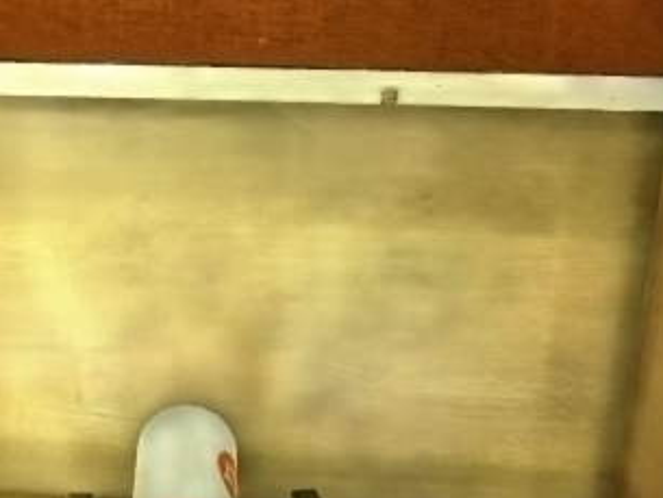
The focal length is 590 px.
> Next: pixel 509,394 or pixel 20,414, which is closer to the camera?
pixel 20,414
> Could you work out the distance between pixel 35,116 and the white bottle seen at 170,488 (cm)? Say it as you would aloud.
twelve centimetres
> Given pixel 55,179 and pixel 524,246, return the one closer to the camera.
pixel 55,179
> Say which is more distant from the camera: pixel 35,116 or pixel 438,333.
pixel 438,333
> distance camera the white bottle seen at 170,488
Report lengths in cm. Say it as you would aloud.
sixteen centimetres
> Need depth of pixel 7,153 from the camera. Report lengths in cm. Say it as you would aloud.
sixteen centimetres
> What's the distance between pixel 524,246 and pixel 7,153 (cm)? Say it as you would aloud.
seventeen centimetres
